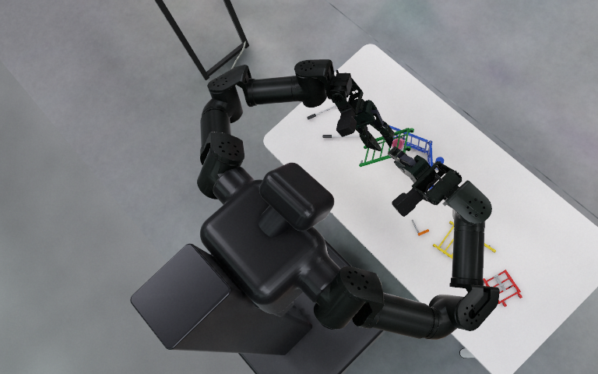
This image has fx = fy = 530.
> Would you say pixel (586, 231) sits under 9 feet away from the camera? Return a boolean.
true
> How far from the camera would you say pixel (268, 101) is? Answer in feet. Answer in a sentence.
That's 5.1 feet.
> What's the distance to the red barred panel at (508, 275) from the camera position? Answer in feet. Tell me briefly.
Around 5.8 feet.
> Please report the distance between the lens and pixel (197, 372). Answer in feet. Tell me briefly.
Close to 8.5 feet.
> closest to cam between pixel (427, 5) and pixel (287, 125)? Answer in a sentence.
Pixel (287, 125) is nearer the lens.
> what is distance of pixel (511, 214) to the camera
Answer in feet. Tell me briefly.
About 6.0 feet.
> How far does the camera sit from pixel (157, 301)? Answer in feet. Tell me briefly.
3.7 feet or so.
